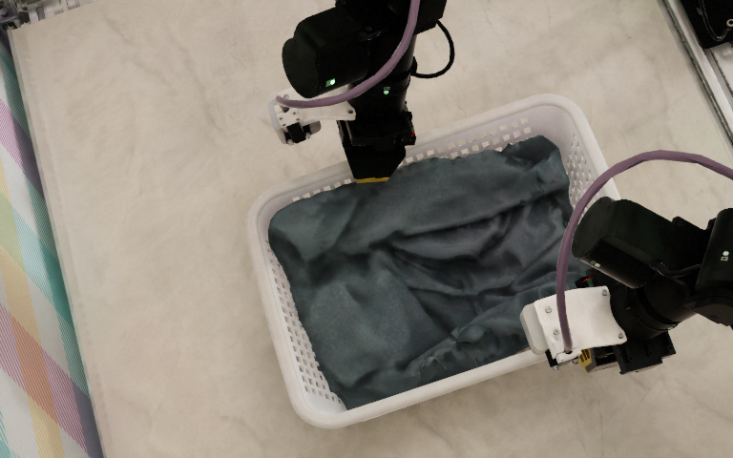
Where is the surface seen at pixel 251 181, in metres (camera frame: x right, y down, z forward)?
(-0.126, -0.052, 1.753)

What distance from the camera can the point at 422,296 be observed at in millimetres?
1601

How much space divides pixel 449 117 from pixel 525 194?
203mm

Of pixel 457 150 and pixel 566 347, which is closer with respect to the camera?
pixel 566 347

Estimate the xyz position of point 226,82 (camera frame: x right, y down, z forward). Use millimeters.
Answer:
(-159, -167, 1817)

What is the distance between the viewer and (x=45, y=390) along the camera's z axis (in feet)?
5.166

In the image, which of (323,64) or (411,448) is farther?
(411,448)

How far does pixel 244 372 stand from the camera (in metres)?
1.653

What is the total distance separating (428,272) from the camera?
1606 millimetres

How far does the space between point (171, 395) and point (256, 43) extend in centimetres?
43.2

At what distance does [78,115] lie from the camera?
183.0cm

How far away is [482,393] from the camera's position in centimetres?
159.9

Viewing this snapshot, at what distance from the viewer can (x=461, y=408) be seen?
1.596 metres

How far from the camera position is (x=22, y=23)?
196.4 centimetres

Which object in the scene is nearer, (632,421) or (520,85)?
(632,421)

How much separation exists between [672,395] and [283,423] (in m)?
0.390

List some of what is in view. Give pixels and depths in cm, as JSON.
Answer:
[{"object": "white plastic basket", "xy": [326, 413], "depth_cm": 149.9}]

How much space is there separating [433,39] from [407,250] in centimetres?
31.7
